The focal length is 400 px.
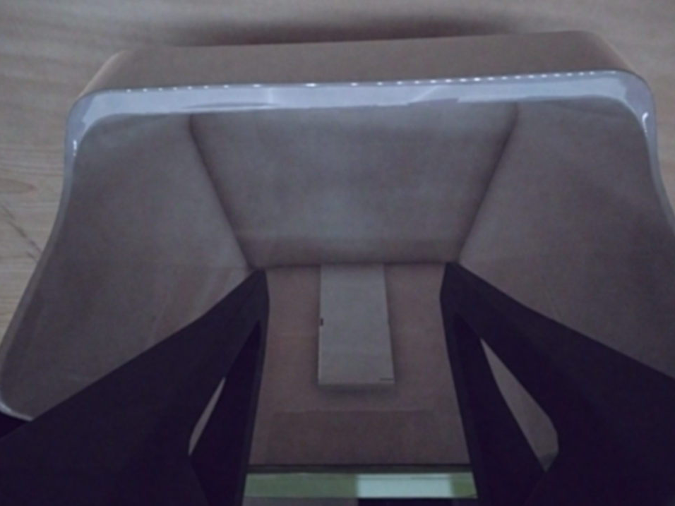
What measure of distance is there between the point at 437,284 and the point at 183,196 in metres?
0.142

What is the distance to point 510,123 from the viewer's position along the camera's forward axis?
15.4 centimetres

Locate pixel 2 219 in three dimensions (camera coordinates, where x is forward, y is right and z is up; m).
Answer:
(0.220, -0.183, 0.018)

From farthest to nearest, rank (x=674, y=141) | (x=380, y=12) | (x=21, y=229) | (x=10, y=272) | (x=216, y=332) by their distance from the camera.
(x=10, y=272) → (x=21, y=229) → (x=674, y=141) → (x=380, y=12) → (x=216, y=332)

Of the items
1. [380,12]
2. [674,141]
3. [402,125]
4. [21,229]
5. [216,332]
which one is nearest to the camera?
[216,332]

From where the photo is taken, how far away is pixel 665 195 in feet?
0.284

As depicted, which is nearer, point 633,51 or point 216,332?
point 216,332

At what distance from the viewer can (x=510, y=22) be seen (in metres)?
0.134

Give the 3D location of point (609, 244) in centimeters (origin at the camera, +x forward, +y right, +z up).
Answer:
(10.3, 6.9, 0.2)

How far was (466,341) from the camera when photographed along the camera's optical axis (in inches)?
4.13

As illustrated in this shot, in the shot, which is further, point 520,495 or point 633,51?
point 633,51

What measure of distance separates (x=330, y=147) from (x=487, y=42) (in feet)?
0.266

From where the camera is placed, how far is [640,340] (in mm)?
94

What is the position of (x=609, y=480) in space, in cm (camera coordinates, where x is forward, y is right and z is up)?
(5.0, 3.4, -2.9)

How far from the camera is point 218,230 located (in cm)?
18.6

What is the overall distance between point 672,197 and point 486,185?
10.7cm

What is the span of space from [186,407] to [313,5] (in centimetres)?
12.5

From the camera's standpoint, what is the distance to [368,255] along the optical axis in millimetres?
227

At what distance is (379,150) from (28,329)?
0.129m

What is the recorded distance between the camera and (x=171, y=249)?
0.459ft

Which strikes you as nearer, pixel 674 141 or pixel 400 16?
pixel 400 16

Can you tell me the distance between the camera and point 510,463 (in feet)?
0.295

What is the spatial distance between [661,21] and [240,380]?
0.175m
